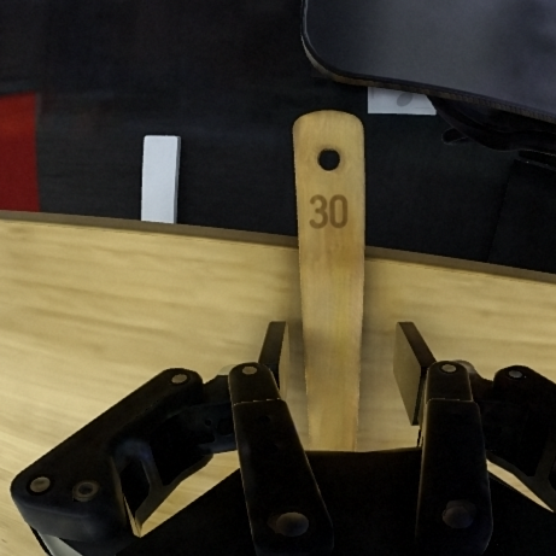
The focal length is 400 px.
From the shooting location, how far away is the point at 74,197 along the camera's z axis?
0.89 meters

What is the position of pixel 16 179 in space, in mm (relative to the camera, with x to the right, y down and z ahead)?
(-691, -256, 883)

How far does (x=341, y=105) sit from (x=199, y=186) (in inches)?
13.67

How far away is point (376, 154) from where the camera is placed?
791mm

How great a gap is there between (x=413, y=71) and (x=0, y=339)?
22.7cm

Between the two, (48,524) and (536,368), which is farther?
(536,368)

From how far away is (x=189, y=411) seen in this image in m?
0.10

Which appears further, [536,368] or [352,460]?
[536,368]

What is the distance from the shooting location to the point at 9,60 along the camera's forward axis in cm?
76.1

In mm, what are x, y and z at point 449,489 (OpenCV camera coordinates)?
(26, 34, 54)

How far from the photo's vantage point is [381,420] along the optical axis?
0.573 ft

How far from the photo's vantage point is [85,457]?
7.0 cm

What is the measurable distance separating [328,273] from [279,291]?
0.03m

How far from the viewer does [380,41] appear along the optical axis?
104mm

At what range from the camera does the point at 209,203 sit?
34.14 inches

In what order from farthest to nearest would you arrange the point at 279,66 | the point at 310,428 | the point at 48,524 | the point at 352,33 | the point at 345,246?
the point at 279,66, the point at 310,428, the point at 345,246, the point at 352,33, the point at 48,524

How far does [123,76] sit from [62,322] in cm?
79.3

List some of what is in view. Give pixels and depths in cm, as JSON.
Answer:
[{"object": "wooden spatula", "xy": [333, 255], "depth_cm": 13.6}]
